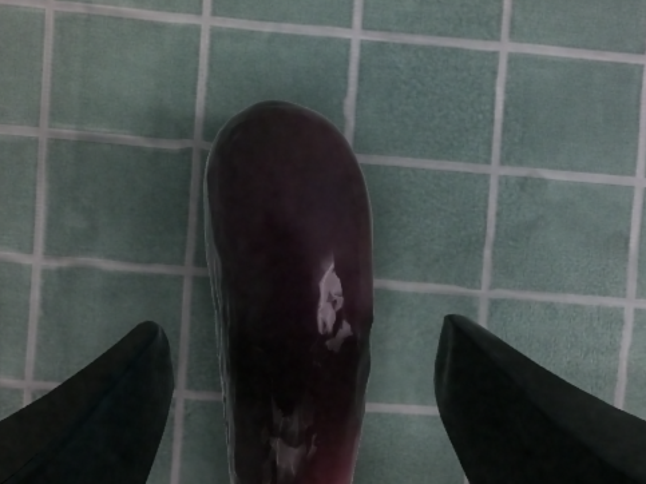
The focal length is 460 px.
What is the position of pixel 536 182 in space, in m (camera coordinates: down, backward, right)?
(-0.019, -0.149, 0.068)

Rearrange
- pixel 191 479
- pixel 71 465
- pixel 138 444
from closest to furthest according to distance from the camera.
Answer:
pixel 71 465 → pixel 138 444 → pixel 191 479

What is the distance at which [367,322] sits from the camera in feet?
0.374

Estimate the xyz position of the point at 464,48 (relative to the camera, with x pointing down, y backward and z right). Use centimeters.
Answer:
(-6.1, -15.1, 4.5)

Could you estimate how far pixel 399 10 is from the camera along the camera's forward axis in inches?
5.92

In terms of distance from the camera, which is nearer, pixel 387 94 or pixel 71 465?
pixel 71 465

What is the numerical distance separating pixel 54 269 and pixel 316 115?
95 millimetres

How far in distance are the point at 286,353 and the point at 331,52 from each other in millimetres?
98

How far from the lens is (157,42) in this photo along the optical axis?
14.7 cm

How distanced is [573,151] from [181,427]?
153 millimetres

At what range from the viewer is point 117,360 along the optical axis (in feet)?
0.297

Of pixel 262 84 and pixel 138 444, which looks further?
pixel 262 84

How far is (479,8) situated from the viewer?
0.498 feet

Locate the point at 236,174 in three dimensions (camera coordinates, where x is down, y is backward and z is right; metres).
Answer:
(-0.015, -0.106, -0.020)

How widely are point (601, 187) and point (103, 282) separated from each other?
0.161m

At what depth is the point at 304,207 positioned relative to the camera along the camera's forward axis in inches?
4.04

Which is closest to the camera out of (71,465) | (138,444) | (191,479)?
(71,465)

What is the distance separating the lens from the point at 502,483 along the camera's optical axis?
8.4 cm

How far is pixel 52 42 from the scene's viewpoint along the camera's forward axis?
0.144m

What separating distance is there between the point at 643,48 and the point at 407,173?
0.086 metres

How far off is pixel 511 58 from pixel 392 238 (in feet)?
0.226

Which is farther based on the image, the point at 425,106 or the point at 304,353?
the point at 425,106

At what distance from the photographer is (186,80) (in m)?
0.147
